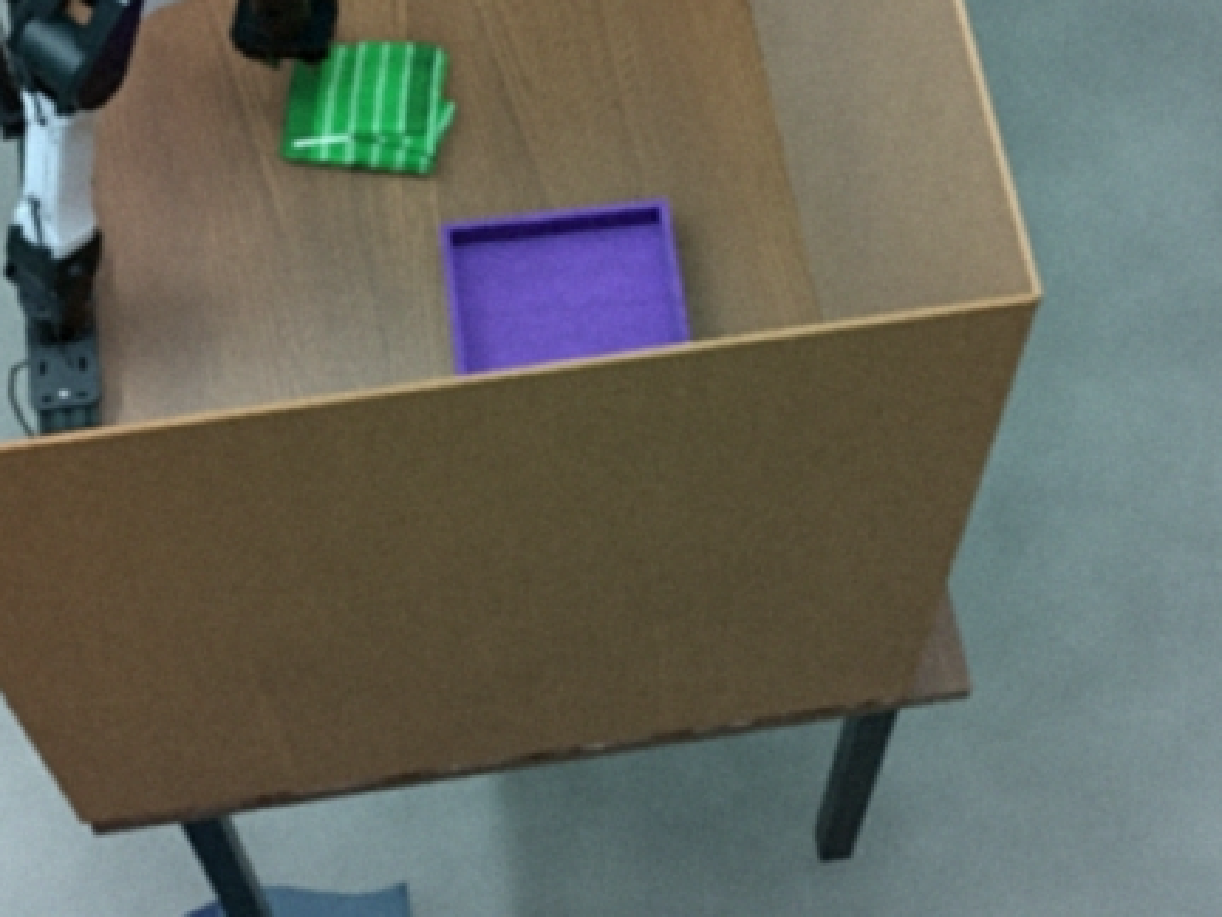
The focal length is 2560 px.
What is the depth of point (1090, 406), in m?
3.404
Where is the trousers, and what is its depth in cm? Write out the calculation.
Location: (360, 94)
Edges: (288, 95), (454, 111)
Size in pixels = sqrt((454 - 288)**2 + (111 - 95)**2) = 167 px
Actual size ~ 17.7 cm
Distance = focal length * actual size / size in pixels = 2560 * 17.7 / 167 = 271.3 cm
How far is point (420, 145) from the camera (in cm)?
268.4
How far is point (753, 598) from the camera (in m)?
2.141
